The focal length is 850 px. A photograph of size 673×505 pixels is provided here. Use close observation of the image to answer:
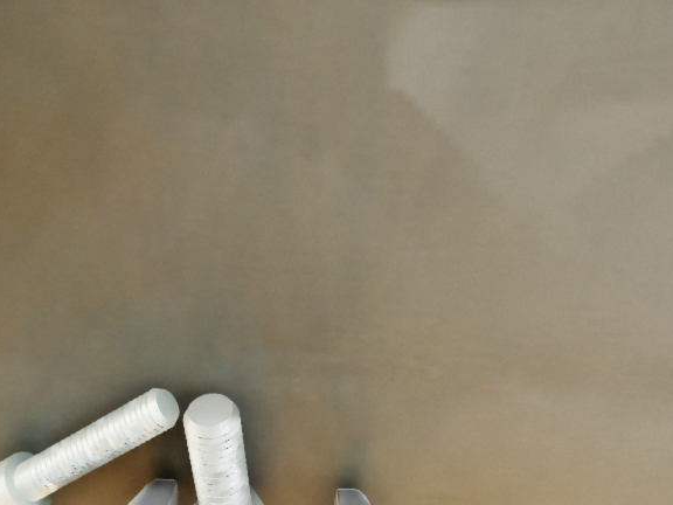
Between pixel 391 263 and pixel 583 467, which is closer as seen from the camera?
pixel 391 263

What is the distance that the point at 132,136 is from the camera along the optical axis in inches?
2.84

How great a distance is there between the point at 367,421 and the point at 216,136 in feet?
0.130

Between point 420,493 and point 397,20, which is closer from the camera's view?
point 397,20

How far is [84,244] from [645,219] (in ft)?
0.170

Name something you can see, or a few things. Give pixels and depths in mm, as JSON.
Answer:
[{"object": "screw", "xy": [48, 476], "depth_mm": 93}]

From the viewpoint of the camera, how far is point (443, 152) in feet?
0.242

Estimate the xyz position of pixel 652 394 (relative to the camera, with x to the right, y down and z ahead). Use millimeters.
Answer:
(34, 15, 94)

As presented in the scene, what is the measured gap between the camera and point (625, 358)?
3.55 inches

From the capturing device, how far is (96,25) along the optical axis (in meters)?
0.066

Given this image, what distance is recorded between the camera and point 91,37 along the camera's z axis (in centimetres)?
6.7

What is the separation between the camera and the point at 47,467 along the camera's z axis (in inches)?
3.64

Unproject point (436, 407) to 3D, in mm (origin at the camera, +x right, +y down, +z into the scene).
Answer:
(11, 17, 95)

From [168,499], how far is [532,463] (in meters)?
0.042

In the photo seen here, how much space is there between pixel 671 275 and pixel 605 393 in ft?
0.056

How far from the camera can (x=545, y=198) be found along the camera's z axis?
7.7 centimetres

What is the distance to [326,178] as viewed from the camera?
2.96 inches
